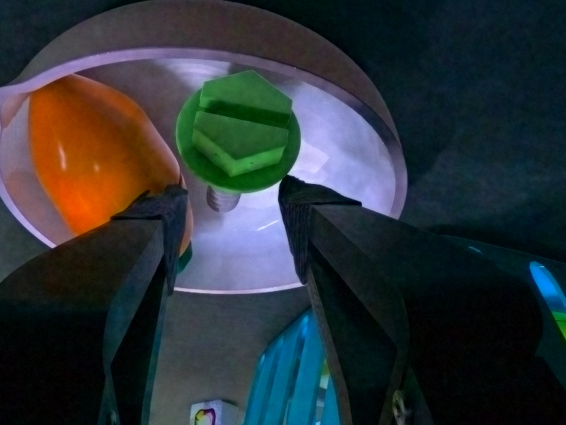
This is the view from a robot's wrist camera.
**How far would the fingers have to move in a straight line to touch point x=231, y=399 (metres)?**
0.338

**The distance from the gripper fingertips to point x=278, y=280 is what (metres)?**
0.055

